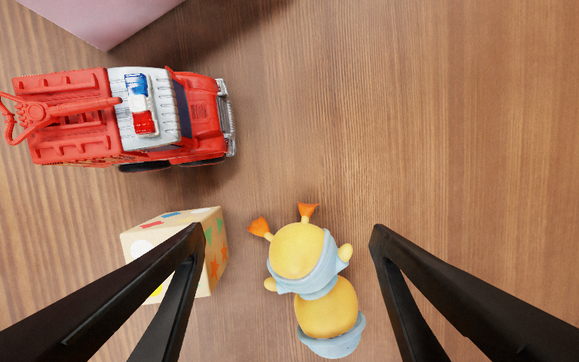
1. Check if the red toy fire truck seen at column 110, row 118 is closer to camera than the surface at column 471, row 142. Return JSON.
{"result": true}
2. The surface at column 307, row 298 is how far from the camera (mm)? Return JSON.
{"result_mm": 149}
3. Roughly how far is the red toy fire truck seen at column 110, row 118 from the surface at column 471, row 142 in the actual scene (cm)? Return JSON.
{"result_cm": 25.9}
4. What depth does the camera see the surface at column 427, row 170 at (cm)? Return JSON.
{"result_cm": 17.9}
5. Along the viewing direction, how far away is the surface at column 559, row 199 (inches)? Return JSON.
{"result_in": 7.3}
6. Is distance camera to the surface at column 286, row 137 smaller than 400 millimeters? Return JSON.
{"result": true}
